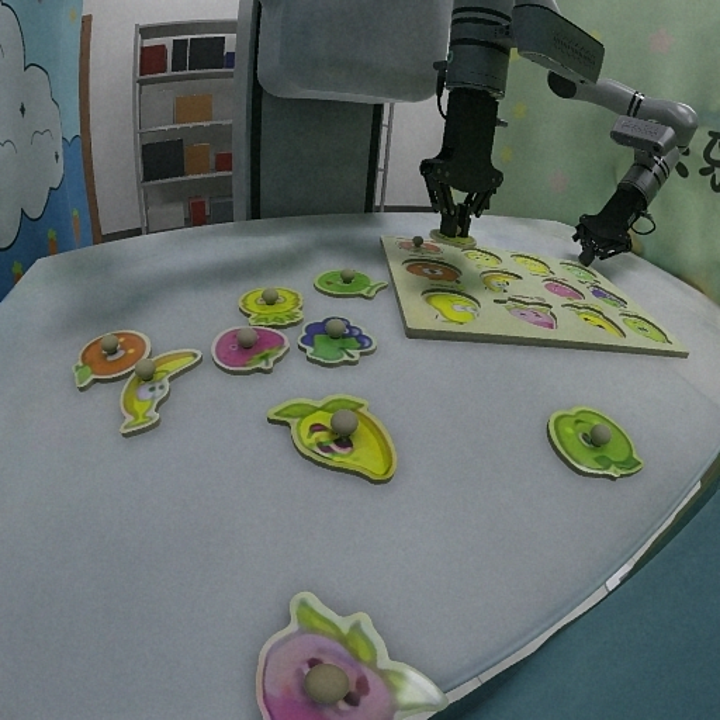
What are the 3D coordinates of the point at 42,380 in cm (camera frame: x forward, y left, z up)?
(18.1, 20.5, -1.3)

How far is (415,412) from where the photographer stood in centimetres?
19.2

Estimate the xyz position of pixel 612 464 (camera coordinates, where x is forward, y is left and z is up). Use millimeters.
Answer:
(160, -132, -55)

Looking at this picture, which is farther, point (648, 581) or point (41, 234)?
point (41, 234)

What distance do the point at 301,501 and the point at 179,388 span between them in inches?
3.92

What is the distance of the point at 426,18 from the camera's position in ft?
0.96

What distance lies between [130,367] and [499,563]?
8.57 inches

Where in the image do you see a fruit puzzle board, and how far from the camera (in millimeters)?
[478,276], 345 millimeters

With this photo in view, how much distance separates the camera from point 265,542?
0.13 meters

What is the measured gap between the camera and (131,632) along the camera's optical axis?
86mm

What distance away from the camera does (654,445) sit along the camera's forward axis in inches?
6.97

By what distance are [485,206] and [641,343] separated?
0.666 ft

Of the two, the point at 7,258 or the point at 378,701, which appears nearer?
the point at 378,701

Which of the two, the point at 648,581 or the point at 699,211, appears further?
the point at 699,211

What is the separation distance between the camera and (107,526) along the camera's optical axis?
11.7cm

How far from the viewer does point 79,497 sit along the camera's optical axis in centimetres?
12.5

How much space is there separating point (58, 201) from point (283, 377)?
686 mm

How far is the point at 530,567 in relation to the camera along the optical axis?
12.0 cm
